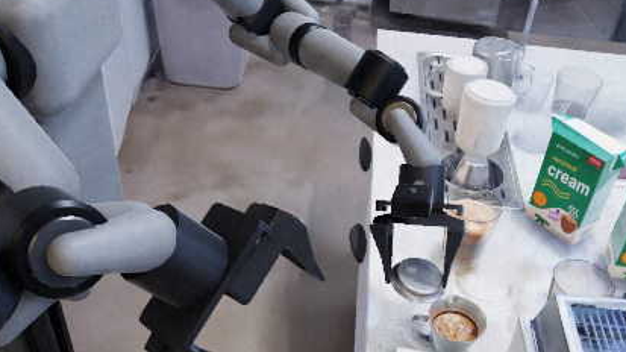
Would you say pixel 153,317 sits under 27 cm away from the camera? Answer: No.
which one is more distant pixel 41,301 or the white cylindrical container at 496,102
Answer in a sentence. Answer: The white cylindrical container at 496,102 sits farther back.
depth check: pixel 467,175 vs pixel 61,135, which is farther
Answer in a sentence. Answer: It would be pixel 467,175.
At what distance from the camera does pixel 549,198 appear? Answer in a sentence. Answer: It's roughly 100.8 cm from the lens.
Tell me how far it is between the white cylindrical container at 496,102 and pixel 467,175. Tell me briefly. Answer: Straight line: 13.5 cm.
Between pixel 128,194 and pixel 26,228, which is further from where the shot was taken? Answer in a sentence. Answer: It would be pixel 128,194.
